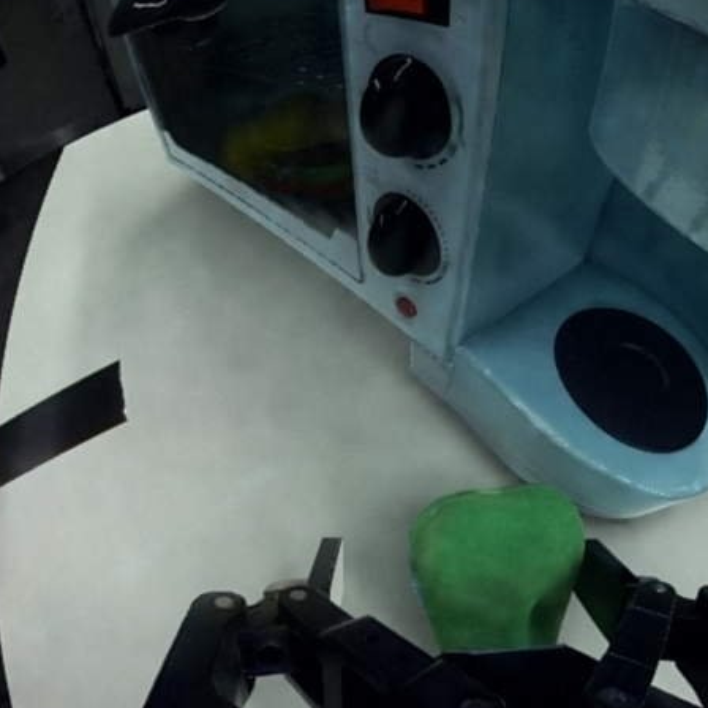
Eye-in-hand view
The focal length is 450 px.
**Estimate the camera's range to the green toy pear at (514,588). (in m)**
Approx. 0.121 m

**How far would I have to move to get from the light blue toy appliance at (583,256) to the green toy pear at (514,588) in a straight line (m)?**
Approx. 0.191 m

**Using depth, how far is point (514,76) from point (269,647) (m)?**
Approx. 0.163 m

